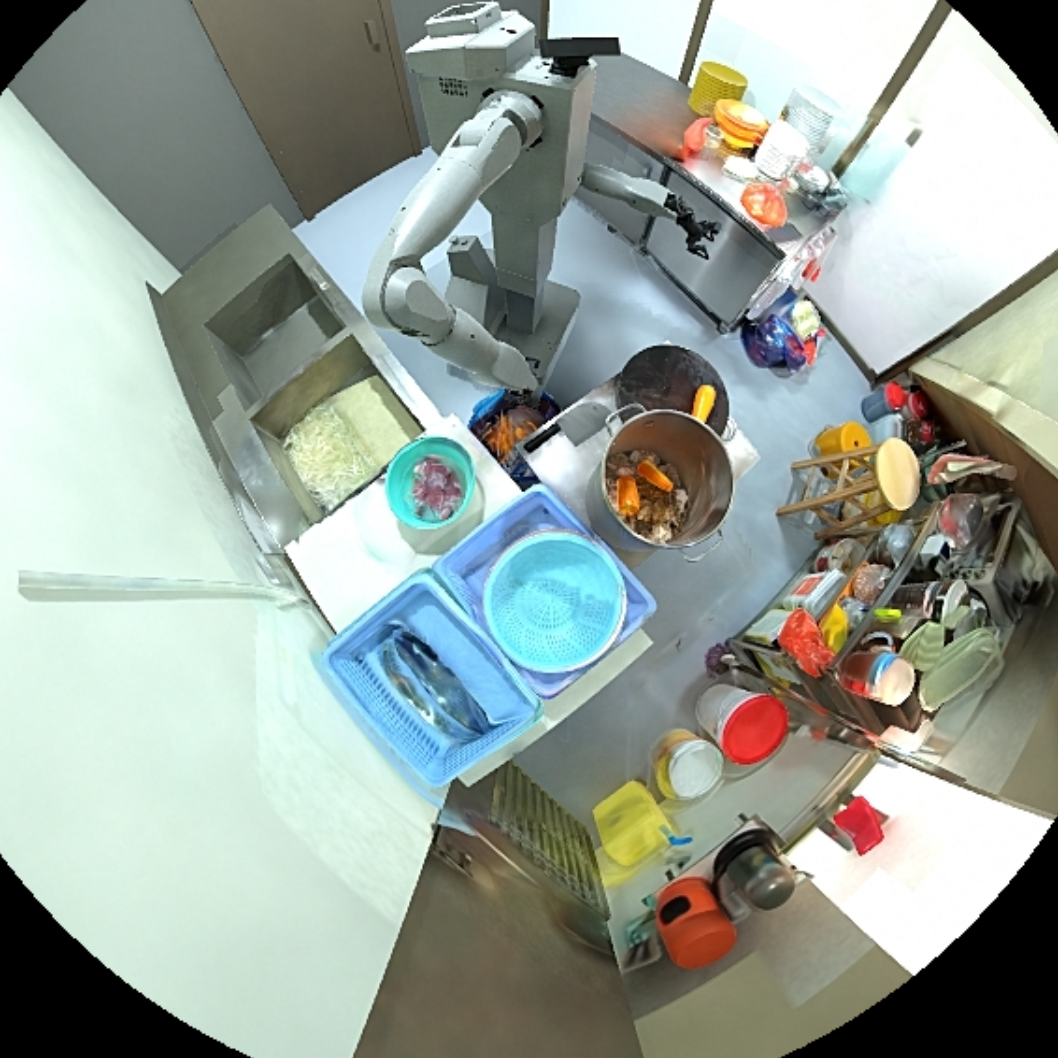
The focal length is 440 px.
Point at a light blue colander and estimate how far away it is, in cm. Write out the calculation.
Pixel: (541, 584)
Edge pixels: (484, 602), (626, 602)
Apparent size = 626 − 484 = 142 px
Actual size ≈ 31.9 cm
Distance from the camera = focal length × actual size ÷ apparent size = 440 × 31.9 ÷ 142 = 98.8 cm
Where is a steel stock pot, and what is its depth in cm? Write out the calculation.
Pixel: (658, 432)
Edge pixels: (646, 550), (681, 411)
Apparent size = √((681 − 646)² + (550 − 411)²) = 143 px
Actual size ≈ 33.0 cm
Distance from the camera = focal length × actual size ÷ apparent size = 440 × 33.0 ÷ 143 = 101.5 cm
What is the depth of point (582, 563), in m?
1.033
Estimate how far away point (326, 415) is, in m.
1.432
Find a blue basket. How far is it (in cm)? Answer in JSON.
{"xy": [455, 632], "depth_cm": 98.4}
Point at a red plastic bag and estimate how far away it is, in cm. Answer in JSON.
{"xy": [806, 653], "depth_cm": 114.4}
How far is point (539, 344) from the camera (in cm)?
182.3
